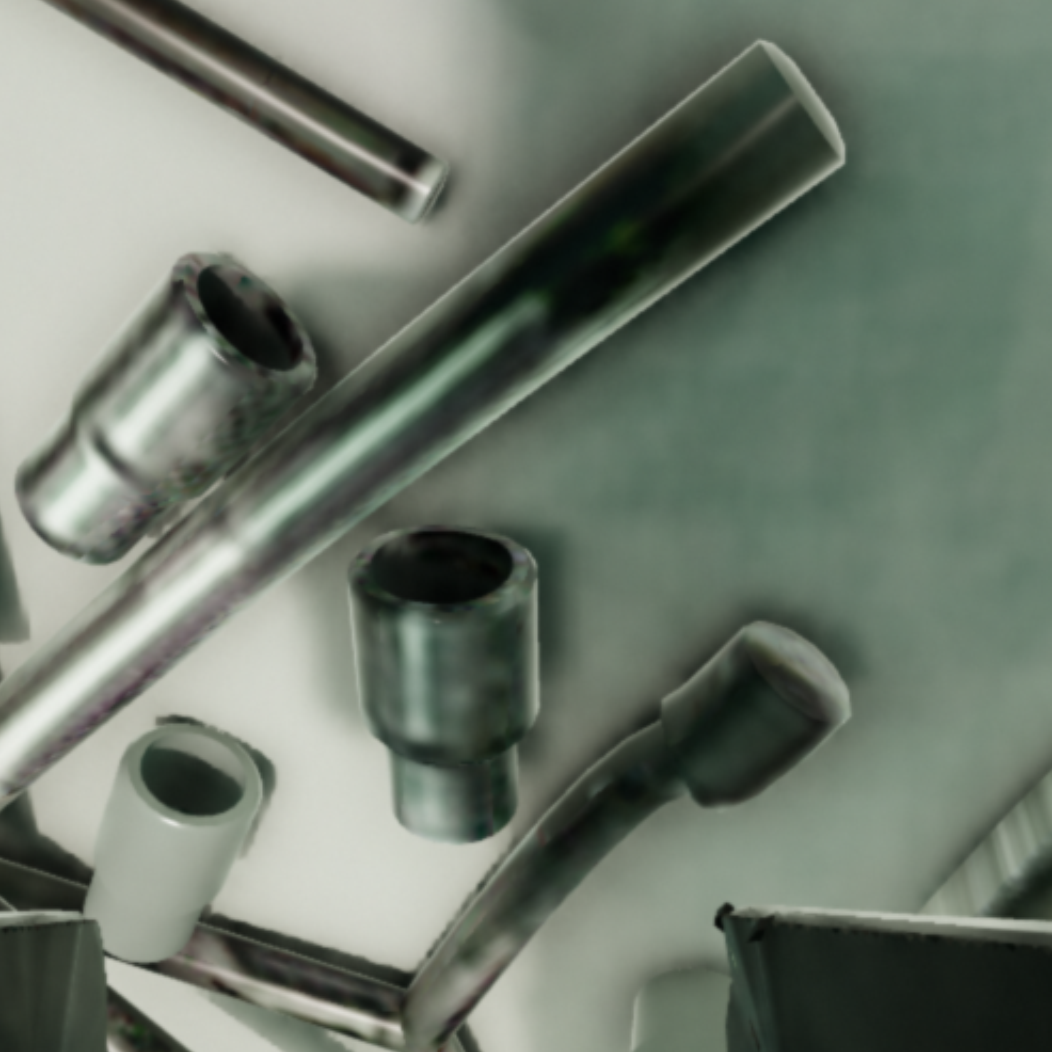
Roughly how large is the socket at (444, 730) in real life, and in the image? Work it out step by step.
Actual span ≈ 4.3 cm
Edges: (441, 525), (446, 844)
Apparent span = √((446 - 441)² + (844 - 525)²) = 319 px
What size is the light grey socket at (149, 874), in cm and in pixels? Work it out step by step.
Actual span ≈ 4.0 cm
Edges: (115, 955), (212, 730)
Apparent span = √((212 - 115)² + (955 - 730)²) = 245 px
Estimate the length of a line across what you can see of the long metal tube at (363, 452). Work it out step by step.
Actual span ≈ 1.5 cm
Edges: (320, 396), (396, 495)
Apparent span = √((396 - 320)² + (495 - 396)²) = 125 px
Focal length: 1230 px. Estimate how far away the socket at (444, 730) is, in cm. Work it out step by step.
Distance from the camera = focal length × actual span / apparent span = 1230 × 4.3 / 319 = 16.6 cm
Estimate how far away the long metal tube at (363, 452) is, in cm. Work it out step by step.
Distance from the camera = focal length × actual span / apparent span = 1230 × 1.5 / 125 = 14.8 cm
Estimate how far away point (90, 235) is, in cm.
16.0
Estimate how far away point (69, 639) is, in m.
0.176
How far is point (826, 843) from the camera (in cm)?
17.9
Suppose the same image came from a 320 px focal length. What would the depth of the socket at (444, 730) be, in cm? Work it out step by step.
Distance from the camera = focal length × actual span / apparent span = 320 × 4.3 / 319 = 4.3 cm
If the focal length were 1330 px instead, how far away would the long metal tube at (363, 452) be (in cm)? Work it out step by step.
Distance from the camera = focal length × actual span / apparent span = 1330 × 1.5 / 125 = 16.0 cm
